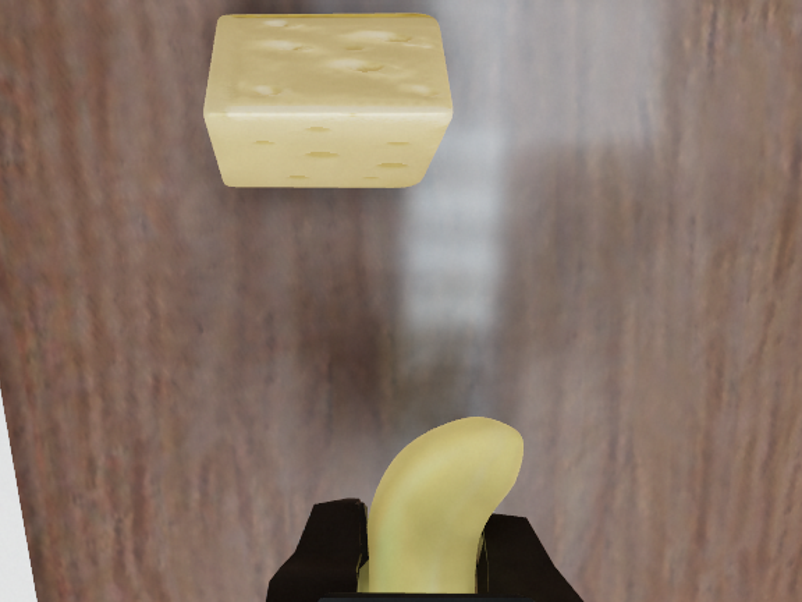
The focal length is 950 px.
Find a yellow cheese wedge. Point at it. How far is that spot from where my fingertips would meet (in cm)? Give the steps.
Where the fingertips would meet: pixel (422, 557), depth ~ 18.6 cm
Yellow cheese wedge: pixel (291, 102), depth ~ 13.7 cm
Forward = object depth - fingertip depth = 13.7 - 18.6 = -4.9 cm
Right of the fingertips ~ -1.9 cm
Down from the fingertips ~ -7.8 cm
Straight-line distance = sqrt(forward**2 + right**2 + down**2) = sqrt((-4.9)**2 + (-1.9)**2 + (-7.8)**2) = 9.4 cm
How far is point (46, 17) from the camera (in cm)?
18.9
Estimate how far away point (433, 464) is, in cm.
16.2
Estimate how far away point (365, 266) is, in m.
0.206
